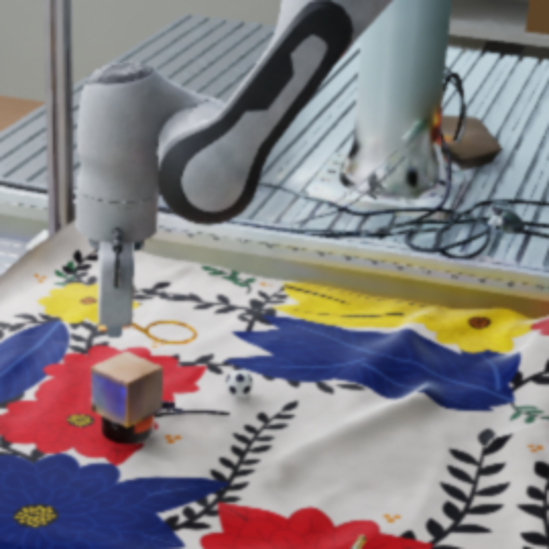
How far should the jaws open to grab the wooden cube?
~0.3 feet
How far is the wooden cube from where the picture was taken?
~5.8 feet
